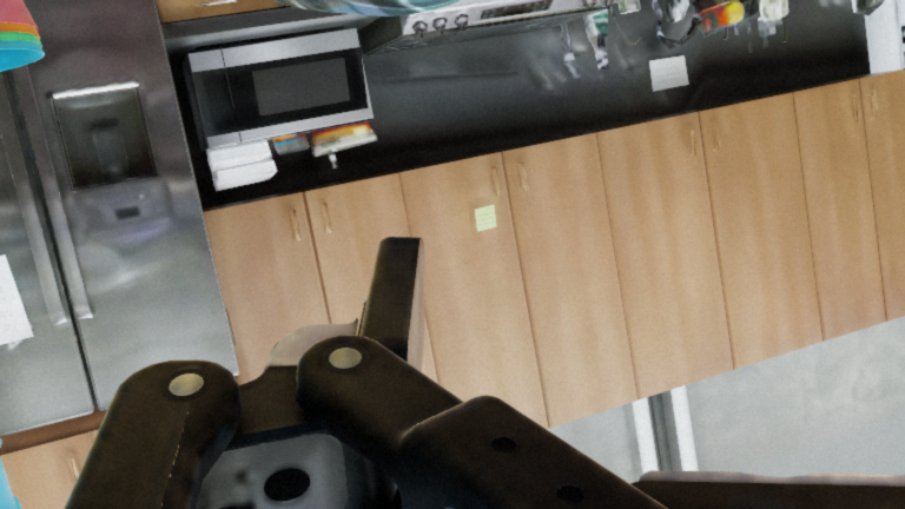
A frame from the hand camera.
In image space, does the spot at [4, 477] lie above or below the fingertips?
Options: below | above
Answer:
below
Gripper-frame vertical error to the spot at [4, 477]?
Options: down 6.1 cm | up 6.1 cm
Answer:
down 6.1 cm
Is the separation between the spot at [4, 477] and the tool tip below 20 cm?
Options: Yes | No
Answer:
Yes
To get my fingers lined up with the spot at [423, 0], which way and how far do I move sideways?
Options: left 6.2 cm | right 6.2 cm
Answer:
left 6.2 cm
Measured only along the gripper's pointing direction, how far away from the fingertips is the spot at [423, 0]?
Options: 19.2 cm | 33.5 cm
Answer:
33.5 cm
